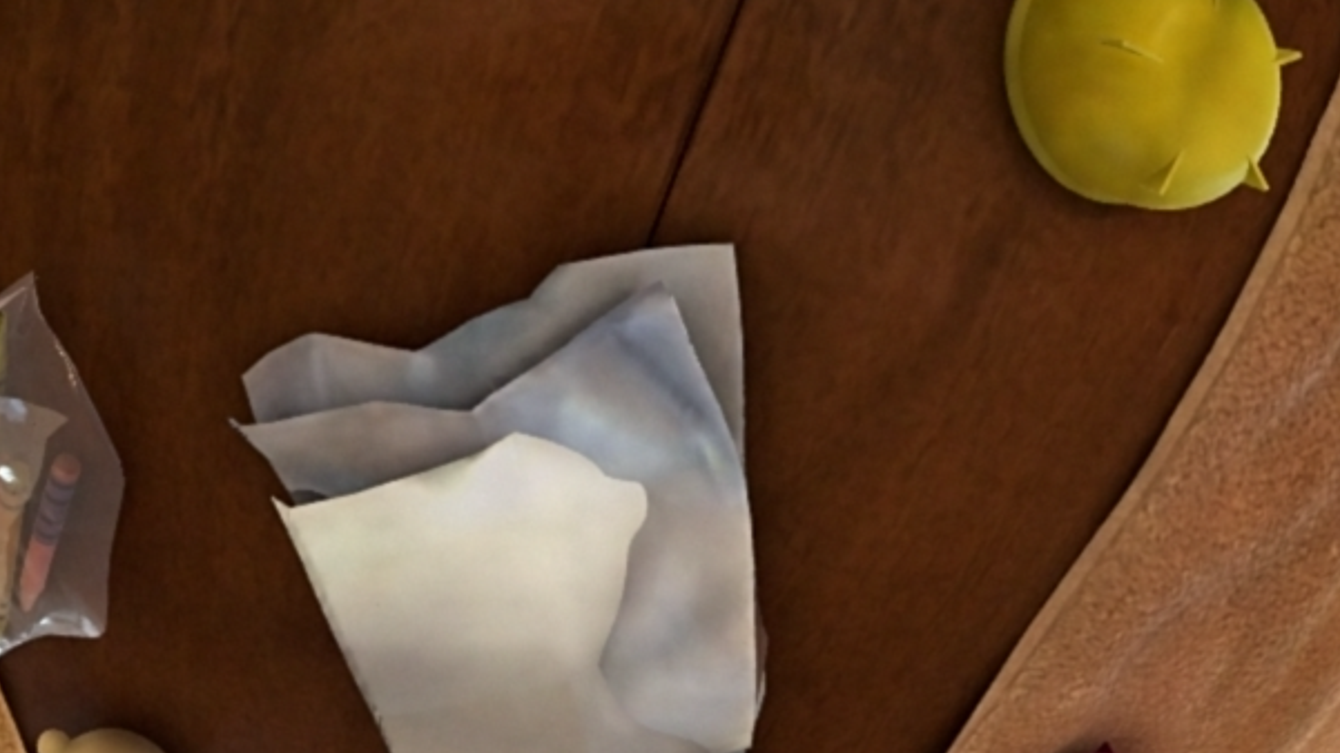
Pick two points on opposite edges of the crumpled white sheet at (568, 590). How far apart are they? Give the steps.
True size ≈ 9.2 cm
Edge pixels: (327, 618), (753, 570)
Size in the image = √((753 − 327)² + (618 − 570)²) = 429 px
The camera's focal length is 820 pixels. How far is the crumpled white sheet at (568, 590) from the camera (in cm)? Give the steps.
Distance from the camera = focal length × true size / size in the image = 820 × 9.2 / 429 = 17.6 cm
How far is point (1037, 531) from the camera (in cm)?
19.2
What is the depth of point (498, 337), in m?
0.166
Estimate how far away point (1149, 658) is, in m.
0.209
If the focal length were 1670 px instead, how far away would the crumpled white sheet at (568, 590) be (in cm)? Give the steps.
Distance from the camera = focal length × true size / size in the image = 1670 × 9.2 / 429 = 35.8 cm
